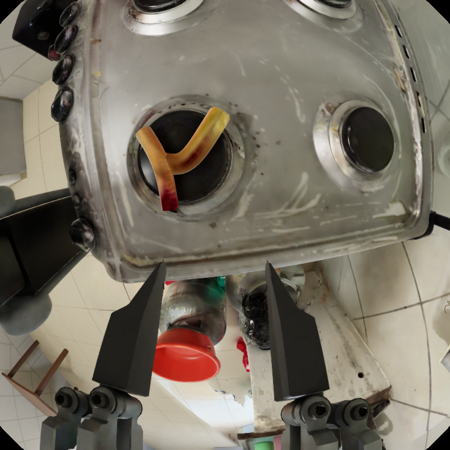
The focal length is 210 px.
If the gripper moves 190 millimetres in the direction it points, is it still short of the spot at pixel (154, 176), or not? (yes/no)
no
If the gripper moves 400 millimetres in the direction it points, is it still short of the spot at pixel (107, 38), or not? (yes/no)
no
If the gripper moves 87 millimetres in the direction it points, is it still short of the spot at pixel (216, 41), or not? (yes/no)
yes
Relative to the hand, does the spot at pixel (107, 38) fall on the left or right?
left
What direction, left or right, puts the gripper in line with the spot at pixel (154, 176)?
left
